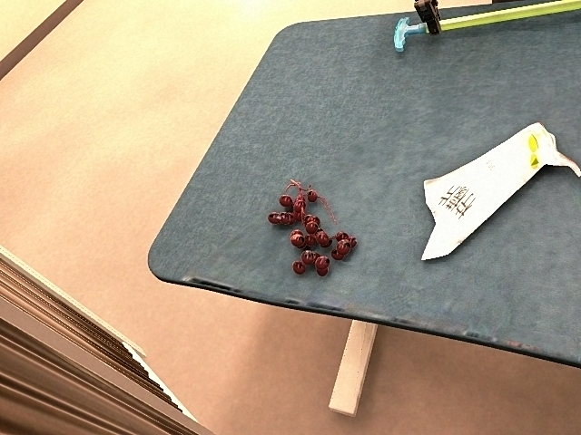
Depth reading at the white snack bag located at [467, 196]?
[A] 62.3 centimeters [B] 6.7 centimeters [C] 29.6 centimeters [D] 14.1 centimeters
A
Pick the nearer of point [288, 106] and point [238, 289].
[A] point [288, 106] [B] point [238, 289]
B
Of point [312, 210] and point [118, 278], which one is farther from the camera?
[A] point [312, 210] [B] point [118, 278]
B
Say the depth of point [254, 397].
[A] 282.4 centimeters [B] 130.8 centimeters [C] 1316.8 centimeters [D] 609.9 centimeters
B
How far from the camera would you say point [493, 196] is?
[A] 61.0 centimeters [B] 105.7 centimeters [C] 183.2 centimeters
A
